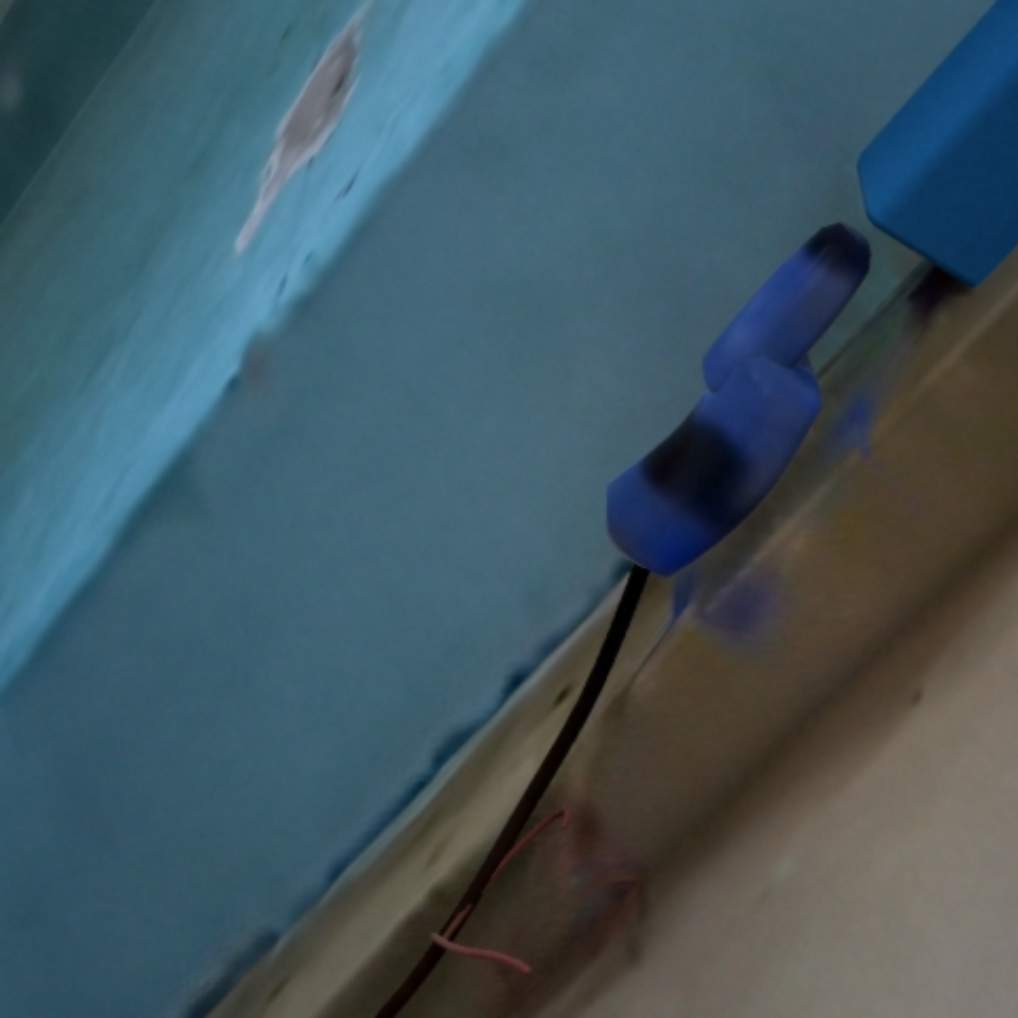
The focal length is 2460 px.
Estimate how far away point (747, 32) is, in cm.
51.4
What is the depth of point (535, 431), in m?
0.577
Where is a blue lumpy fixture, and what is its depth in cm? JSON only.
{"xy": [773, 361], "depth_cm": 51.9}
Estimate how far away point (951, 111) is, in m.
0.496
